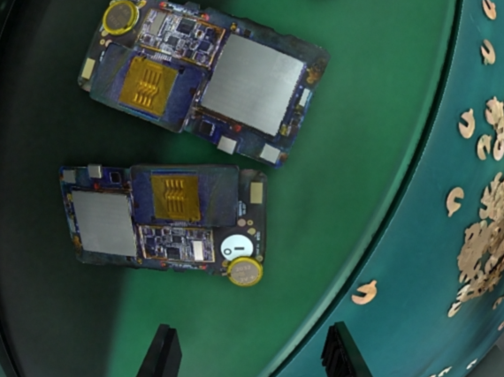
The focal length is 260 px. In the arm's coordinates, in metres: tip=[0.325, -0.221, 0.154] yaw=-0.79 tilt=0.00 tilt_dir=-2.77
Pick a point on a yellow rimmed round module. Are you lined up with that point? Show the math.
Yellow rimmed round module: at (249, 275)
Where the gripper would land: (250, 272)
Offset right in the picture ≈ 0.000 m
Offset up in the picture ≈ -0.001 m
Picture right, in the arm's axes = (cos(yaw), sin(yaw)) = (cos(-0.79), sin(-0.79)) = (0.704, -0.710)
Picture up, in the arm's axes = (-sin(yaw), cos(yaw)) = (0.710, 0.704)
Move = offset right × picture right + offset up × picture up = 0.000 × (0.704, -0.710) + (-0.001) × (0.710, 0.704) = (-0.001, -0.001) m
Target = tip + move = (0.325, -0.221) + (-0.001, -0.001) = (0.324, -0.222) m
Length of the move = √((-0.001)² + (-0.001)²) = 0.001 m
Lined up (within 0.02 m)? 0.001 < 0.02, so yes
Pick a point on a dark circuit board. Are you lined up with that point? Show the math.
Dark circuit board: at (232, 210)
Where the gripper would land: (250, 272)
Offset right in the picture ≈ -0.009 m
Offset up in the picture ≈ 0.040 m
Picture right, in the arm's axes = (cos(yaw), sin(yaw)) = (cos(-0.79), sin(-0.79)) = (0.704, -0.710)
Picture up, in the arm's axes = (-sin(yaw), cos(yaw)) = (0.710, 0.704)
Move = offset right × picture right + offset up × picture up = -0.009 × (0.704, -0.710) + 0.040 × (0.710, 0.704) = (0.022, 0.035) m
Target = tip + move = (0.325, -0.221) + (0.022, 0.035) = (0.347, -0.186) m
Length of the move = √(0.022² + 0.035²) = 0.041 m
Lined up (within 0.02 m)? 0.041 ≥ 0.02, so no
